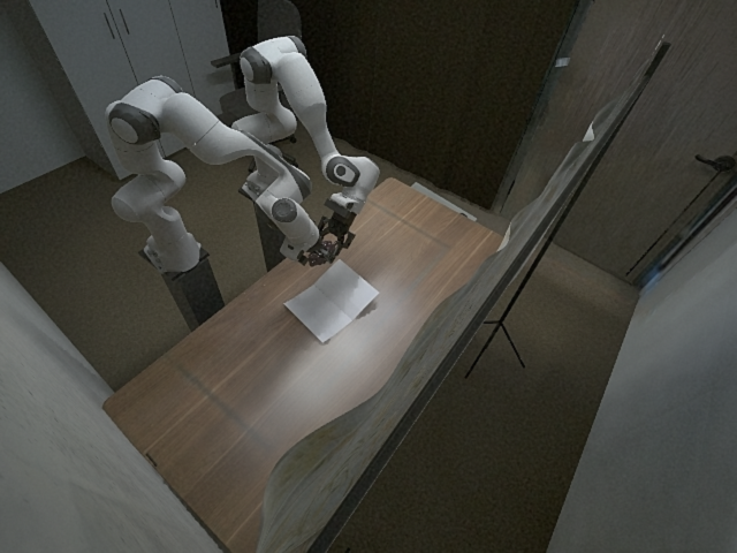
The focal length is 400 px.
Give the depth of the white paper at (342, 305) relative to the camera.
[1] 1.48 meters [2] 4.64 meters [3] 2.62 meters
[1]

Is point (483, 468) less than 4.5 meters away from where the picture was taken?
[1] Yes [2] No
[1]

What depth would a depth sensor at the camera report for point (253, 365)?
[1] 2.09 meters [2] 1.32 meters
[2]

